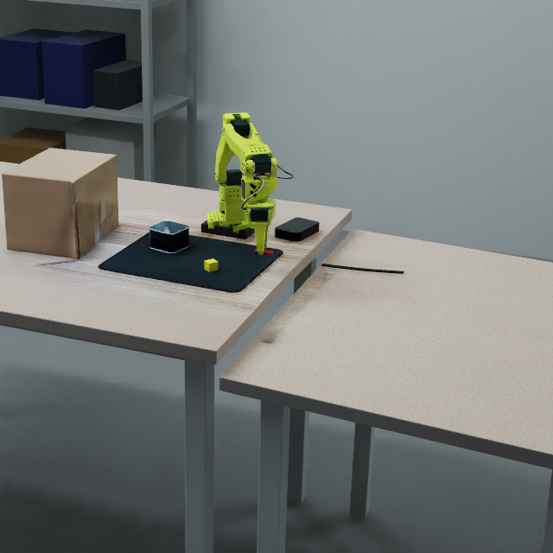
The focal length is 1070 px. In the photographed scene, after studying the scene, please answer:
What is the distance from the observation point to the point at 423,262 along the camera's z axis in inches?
86.86

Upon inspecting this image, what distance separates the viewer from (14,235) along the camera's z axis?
206.0cm

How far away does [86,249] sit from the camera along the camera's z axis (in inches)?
81.78

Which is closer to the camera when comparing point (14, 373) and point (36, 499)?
point (36, 499)

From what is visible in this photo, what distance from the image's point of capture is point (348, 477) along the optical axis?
271.6 cm

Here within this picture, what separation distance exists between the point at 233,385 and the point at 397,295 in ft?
1.54

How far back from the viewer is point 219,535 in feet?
8.11

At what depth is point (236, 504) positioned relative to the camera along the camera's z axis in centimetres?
259.1

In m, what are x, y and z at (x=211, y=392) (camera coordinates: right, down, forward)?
(-0.111, 0.198, 1.820)

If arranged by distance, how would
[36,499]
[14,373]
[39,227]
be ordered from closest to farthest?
[39,227] → [36,499] → [14,373]

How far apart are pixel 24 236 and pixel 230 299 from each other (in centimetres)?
45.4

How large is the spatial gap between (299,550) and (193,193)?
33.42 inches

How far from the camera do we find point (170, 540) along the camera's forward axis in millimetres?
2449

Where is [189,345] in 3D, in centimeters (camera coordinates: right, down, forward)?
(-13.9, 11.0, 170.6)

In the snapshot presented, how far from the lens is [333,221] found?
2.29 meters

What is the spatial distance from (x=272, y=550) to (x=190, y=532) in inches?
6.53

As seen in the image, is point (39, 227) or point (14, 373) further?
point (14, 373)
